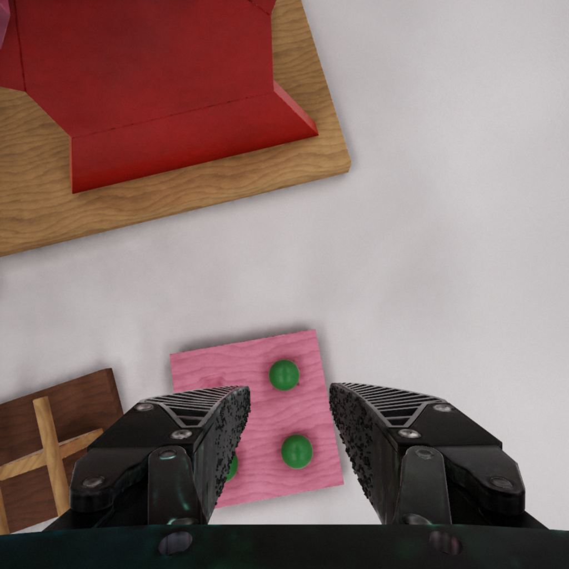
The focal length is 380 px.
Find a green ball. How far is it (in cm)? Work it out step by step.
Pixel: (288, 375)
Edges: (273, 364), (295, 386)
Size in pixels = √((295 − 273)² + (386 − 364)²) = 31 px
Real size ≈ 1.7 cm
Depth = focal length × real size ÷ size in pixels = 380 × 1.7 ÷ 31 = 20.8 cm
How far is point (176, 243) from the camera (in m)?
0.247
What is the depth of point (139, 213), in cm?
23.6
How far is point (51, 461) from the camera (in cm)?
17.0
